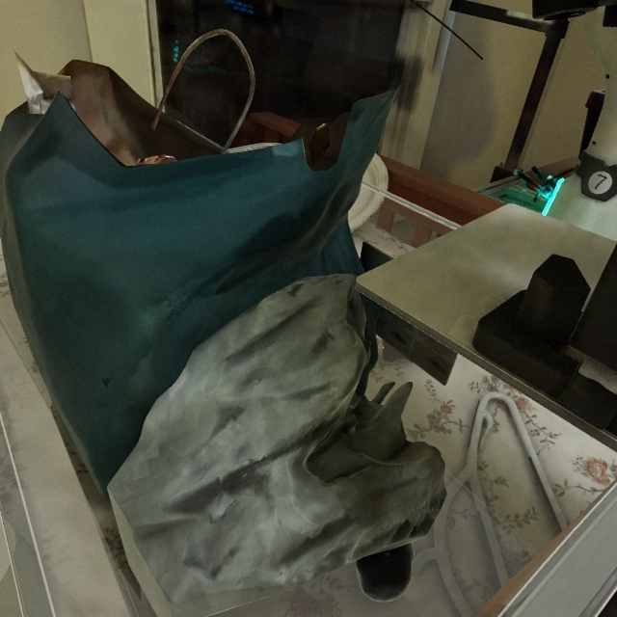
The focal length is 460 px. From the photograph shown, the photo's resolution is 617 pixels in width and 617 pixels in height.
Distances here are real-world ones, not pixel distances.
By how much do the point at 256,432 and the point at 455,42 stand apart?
1.681 m

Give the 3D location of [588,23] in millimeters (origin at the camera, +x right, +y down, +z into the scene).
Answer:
(415, -422, 687)

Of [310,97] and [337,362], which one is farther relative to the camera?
[310,97]

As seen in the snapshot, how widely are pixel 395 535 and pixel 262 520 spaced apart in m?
0.106

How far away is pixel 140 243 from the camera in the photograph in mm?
305

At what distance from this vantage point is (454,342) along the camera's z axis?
0.850 feet

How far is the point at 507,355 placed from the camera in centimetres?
23.7

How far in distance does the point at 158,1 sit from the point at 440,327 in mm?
1120

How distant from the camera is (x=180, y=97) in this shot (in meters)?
1.177

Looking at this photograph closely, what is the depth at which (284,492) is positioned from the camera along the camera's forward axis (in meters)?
0.299

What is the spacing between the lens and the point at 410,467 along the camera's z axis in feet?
1.146

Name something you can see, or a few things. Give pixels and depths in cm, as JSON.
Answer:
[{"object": "teal bag", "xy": [174, 244], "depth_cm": 30.5}, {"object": "crumpled grey bag", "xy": [297, 501], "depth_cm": 29.8}]

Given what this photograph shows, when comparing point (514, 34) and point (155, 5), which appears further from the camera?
point (514, 34)

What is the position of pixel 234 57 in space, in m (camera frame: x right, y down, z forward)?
(-0.192, -0.654, 1.206)

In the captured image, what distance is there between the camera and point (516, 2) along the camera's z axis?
5.396 feet

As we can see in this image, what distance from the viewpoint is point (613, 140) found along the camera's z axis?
2.339 feet

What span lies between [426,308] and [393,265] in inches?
1.97

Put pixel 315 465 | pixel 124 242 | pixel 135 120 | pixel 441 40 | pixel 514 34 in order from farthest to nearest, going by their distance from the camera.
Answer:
pixel 514 34
pixel 441 40
pixel 135 120
pixel 315 465
pixel 124 242
